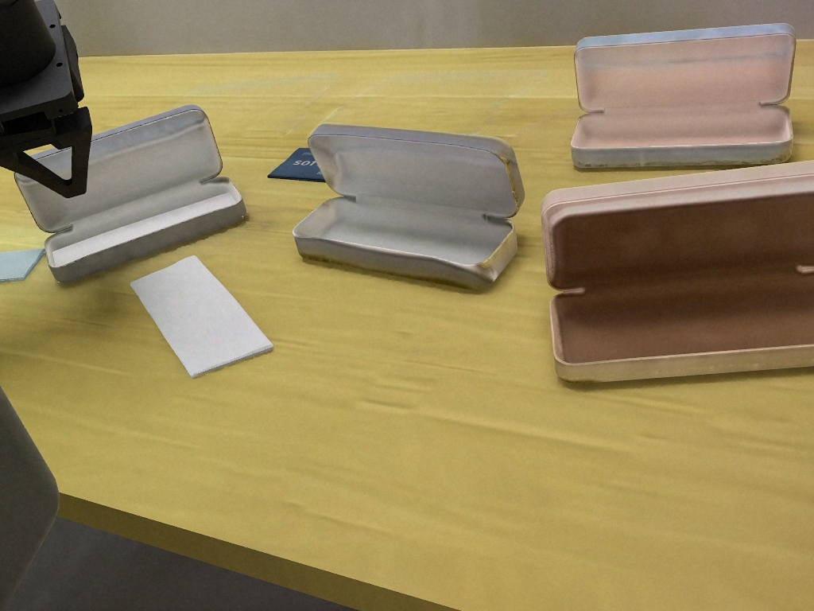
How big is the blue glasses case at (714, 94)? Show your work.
Real span ≈ 16.0 cm
Edges: (577, 97), (790, 93)
Span in the image = √((790 - 577)² + (97 - 93)²) = 213 px
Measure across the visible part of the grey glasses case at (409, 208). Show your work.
Real span ≈ 9.9 cm
Edges: (398, 276), (423, 130)
Span in the image = √((423 - 398)² + (276 - 130)²) = 148 px
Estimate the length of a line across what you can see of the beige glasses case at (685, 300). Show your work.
Real span ≈ 10.6 cm
Edges: (676, 175), (691, 375)
Span in the image = √((691 - 676)² + (375 - 175)²) = 201 px
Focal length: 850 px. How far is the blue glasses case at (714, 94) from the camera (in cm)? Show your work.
Depth = focal length · real span / span in the image = 850 · 16.0 / 213 = 63.8 cm
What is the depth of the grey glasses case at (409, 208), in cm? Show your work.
Depth = focal length · real span / span in the image = 850 · 9.9 / 148 = 56.9 cm
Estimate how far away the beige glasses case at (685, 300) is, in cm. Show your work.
Depth = focal length · real span / span in the image = 850 · 10.6 / 201 = 44.8 cm
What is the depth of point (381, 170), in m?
0.62
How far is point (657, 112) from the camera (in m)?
0.67
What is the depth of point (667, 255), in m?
0.50
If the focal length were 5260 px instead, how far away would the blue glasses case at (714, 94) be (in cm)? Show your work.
Depth = focal length · real span / span in the image = 5260 · 16.0 / 213 = 395.1 cm
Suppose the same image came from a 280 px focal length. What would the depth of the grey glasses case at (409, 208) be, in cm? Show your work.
Depth = focal length · real span / span in the image = 280 · 9.9 / 148 = 18.7 cm
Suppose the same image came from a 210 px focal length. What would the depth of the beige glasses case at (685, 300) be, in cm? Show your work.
Depth = focal length · real span / span in the image = 210 · 10.6 / 201 = 11.1 cm
